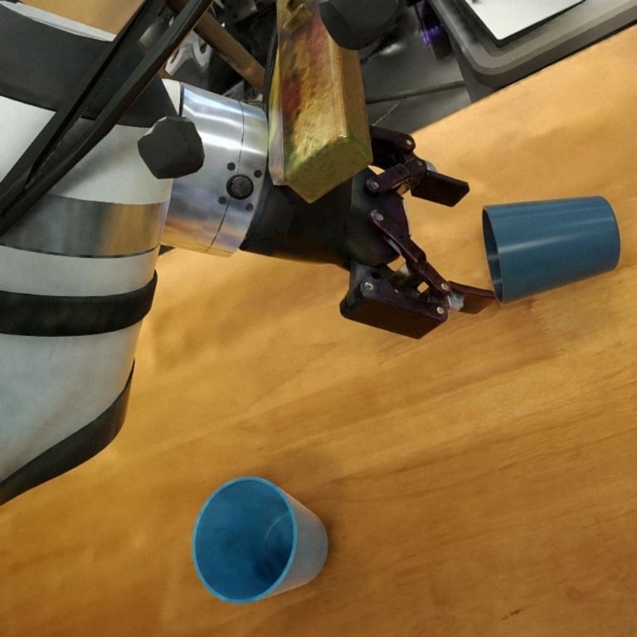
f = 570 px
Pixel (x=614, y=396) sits 40 cm from the camera.
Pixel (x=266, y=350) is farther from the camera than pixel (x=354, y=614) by 12 cm.
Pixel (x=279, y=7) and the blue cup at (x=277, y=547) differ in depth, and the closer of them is pixel (x=279, y=7).
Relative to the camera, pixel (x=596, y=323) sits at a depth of 42 cm.
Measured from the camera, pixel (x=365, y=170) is 37 cm away.
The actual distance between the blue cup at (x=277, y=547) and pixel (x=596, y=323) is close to 30 cm.
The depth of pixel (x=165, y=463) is 52 cm.
